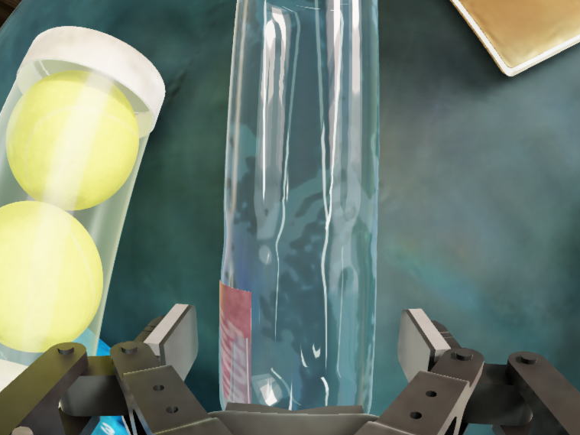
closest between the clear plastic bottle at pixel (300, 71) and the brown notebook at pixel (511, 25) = The clear plastic bottle
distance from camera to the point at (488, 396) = 9.5 cm
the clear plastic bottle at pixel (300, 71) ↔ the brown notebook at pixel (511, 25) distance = 10.5 cm
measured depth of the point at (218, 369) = 19.3 cm
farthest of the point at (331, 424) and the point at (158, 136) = The point at (158, 136)
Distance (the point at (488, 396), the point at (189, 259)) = 14.7 cm
